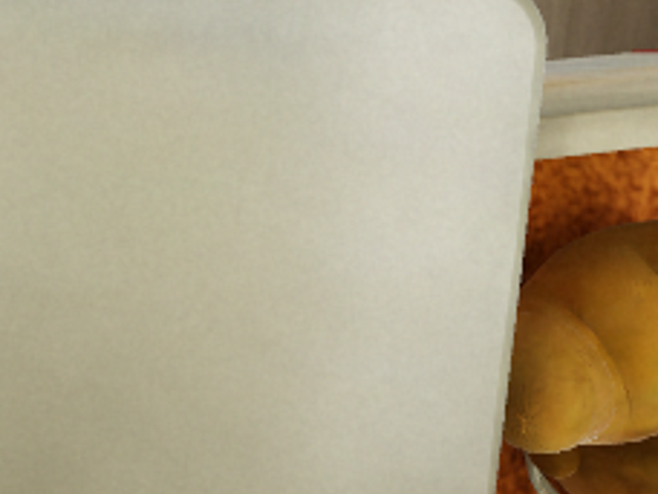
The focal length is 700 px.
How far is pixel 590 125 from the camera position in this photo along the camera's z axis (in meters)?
0.09

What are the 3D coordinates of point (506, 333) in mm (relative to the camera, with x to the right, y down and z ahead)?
(17, 9, 82)

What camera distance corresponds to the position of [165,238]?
2.71 inches

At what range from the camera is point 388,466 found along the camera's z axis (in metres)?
0.08

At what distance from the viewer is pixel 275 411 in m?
0.08

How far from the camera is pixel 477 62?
0.07m

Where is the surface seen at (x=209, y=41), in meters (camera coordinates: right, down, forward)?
(-0.012, -0.020, 0.065)

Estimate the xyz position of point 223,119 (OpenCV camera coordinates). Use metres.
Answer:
(-0.011, -0.013, 0.067)

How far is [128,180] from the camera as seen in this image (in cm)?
6.6

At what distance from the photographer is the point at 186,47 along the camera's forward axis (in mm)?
64

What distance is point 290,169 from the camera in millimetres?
71

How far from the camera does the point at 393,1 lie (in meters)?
0.07
